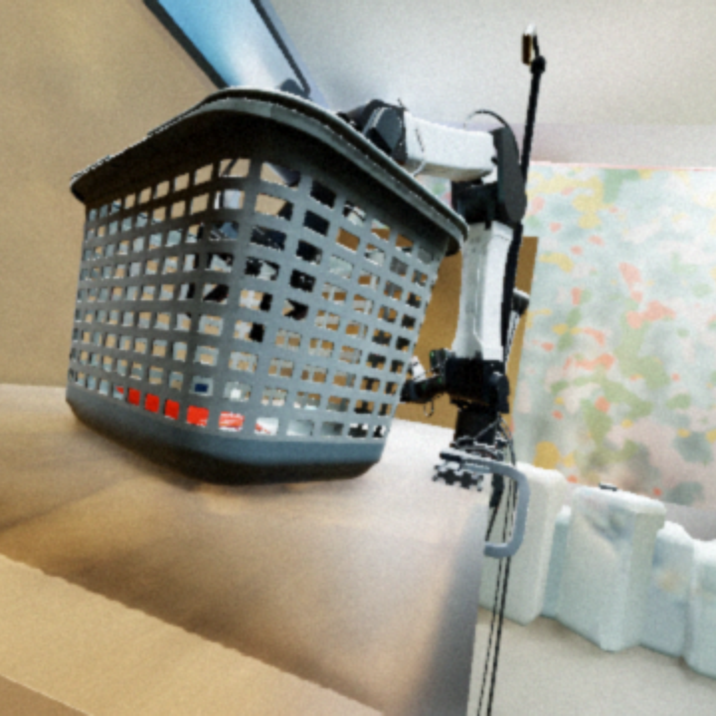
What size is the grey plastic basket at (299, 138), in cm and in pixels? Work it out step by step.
Real size ≈ 29.0 cm
Edges: (166, 470), (311, 101)
Size in pixels = √((311 - 166)² + (470 - 101)²) = 396 px
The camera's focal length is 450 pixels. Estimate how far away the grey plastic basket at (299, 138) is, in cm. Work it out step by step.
Depth = focal length × real size / size in pixels = 450 × 29.0 / 396 = 33.0 cm
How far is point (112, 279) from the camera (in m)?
0.439
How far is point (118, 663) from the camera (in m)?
0.138
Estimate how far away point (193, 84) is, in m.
1.025
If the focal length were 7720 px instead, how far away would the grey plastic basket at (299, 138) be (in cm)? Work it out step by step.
Depth = focal length × real size / size in pixels = 7720 × 29.0 / 396 = 565.4 cm
